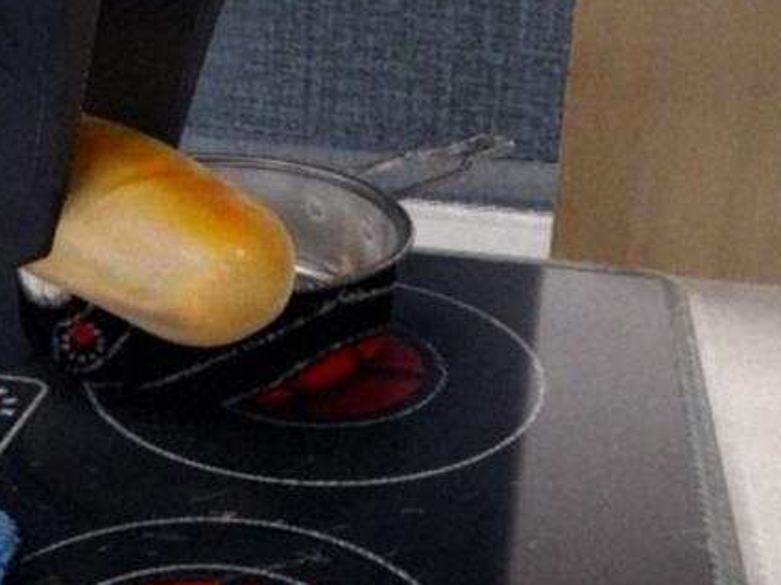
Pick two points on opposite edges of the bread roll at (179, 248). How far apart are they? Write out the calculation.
True size ≈ 4.2 cm
Edge pixels: (67, 193), (288, 302)
Apparent size = √((288 − 67)² + (302 − 193)²) = 246 px
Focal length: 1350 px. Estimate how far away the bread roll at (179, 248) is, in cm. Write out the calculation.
Distance from the camera = focal length × true size ÷ apparent size = 1350 × 4.2 ÷ 246 = 23.0 cm
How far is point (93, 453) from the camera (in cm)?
27.8
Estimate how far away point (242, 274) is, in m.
0.221
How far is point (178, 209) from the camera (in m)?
0.224
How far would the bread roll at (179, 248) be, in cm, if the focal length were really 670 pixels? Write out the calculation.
Distance from the camera = focal length × true size ÷ apparent size = 670 × 4.2 ÷ 246 = 11.4 cm
